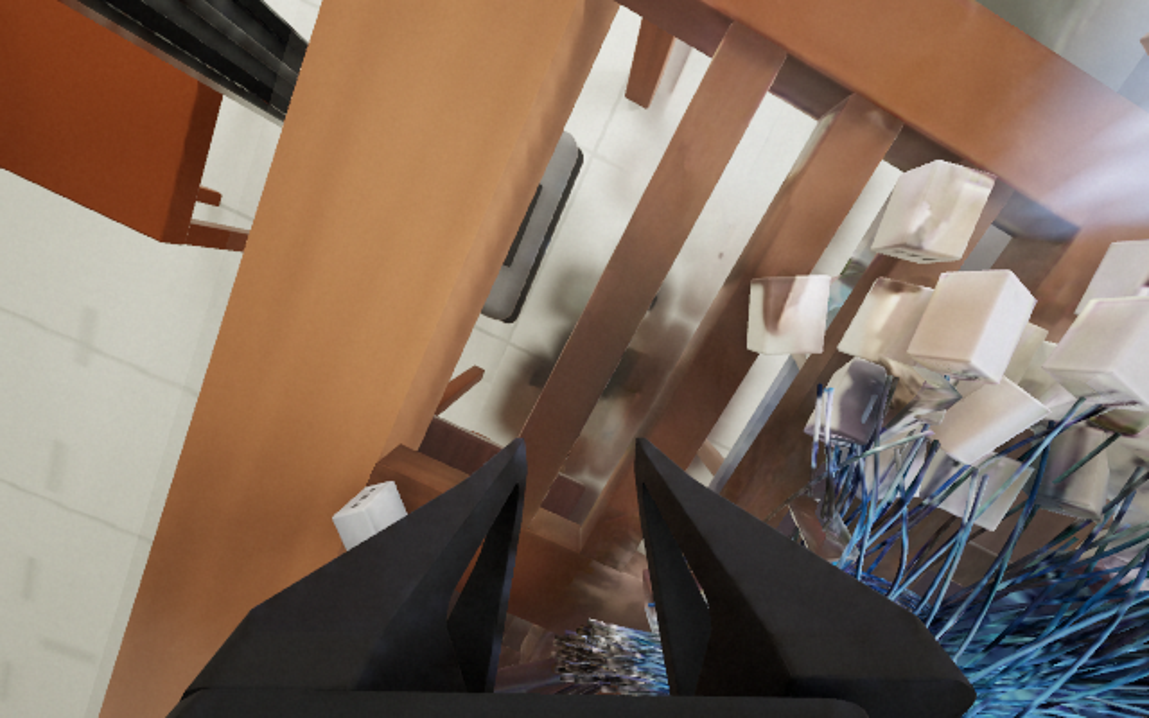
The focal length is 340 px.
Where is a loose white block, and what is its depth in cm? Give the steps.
Location: (772, 313)
Edges: (789, 276), (789, 353)
Size in the image = 353 - 276 = 77 px
True size ~ 3.2 cm
Depth = focal length * true size / size in the image = 340 * 3.2 / 77 = 14.1 cm
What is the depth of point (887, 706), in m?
0.036
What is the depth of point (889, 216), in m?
0.143
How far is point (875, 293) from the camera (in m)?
0.136
